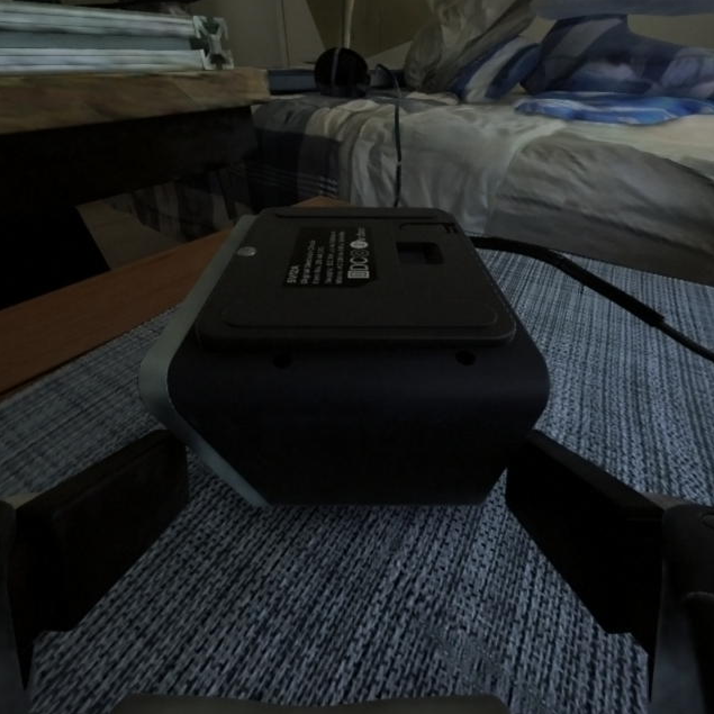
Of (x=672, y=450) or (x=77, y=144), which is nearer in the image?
(x=672, y=450)

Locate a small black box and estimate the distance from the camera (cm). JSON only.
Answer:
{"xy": [281, 315], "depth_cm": 7.0}

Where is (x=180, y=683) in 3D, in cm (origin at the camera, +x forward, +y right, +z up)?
(7.8, -4.3, -7.9)

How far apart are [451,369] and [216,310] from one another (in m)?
0.053

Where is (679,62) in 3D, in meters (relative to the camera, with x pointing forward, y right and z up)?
(0.735, 0.730, 0.667)

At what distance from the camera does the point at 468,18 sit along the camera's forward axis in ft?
2.420

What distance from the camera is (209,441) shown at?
0.241 feet

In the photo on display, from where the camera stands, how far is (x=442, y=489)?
0.296 ft

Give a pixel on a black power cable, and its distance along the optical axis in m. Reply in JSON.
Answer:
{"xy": [559, 259], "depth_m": 0.105}

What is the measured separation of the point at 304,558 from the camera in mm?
98

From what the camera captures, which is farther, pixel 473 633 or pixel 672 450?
pixel 672 450

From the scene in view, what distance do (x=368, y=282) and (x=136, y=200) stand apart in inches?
50.75

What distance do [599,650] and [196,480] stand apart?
0.127m

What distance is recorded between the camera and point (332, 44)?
928 millimetres

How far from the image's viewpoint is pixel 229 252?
0.104 metres

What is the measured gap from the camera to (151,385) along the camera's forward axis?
0.065 meters

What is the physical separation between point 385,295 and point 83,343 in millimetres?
174

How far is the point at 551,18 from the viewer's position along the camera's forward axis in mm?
703

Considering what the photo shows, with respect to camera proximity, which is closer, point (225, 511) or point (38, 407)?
point (225, 511)

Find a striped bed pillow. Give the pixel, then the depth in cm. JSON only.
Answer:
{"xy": [504, 60], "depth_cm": 69.5}
